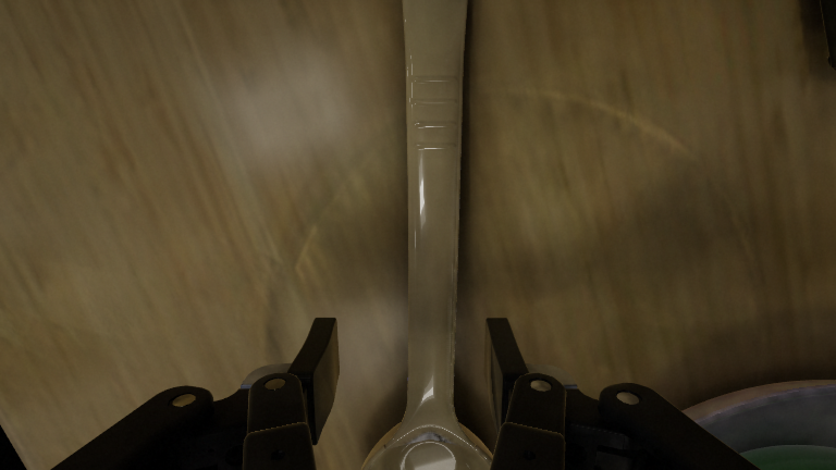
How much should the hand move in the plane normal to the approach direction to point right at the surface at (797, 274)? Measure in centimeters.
right 16.4, up 1.1
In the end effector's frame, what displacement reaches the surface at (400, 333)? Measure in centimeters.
left 0.6, down 1.7, forward 4.0
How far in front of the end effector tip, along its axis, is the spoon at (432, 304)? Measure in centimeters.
1.9
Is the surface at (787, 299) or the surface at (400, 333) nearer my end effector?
surface at (400, 333)
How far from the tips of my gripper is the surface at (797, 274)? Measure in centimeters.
17.0
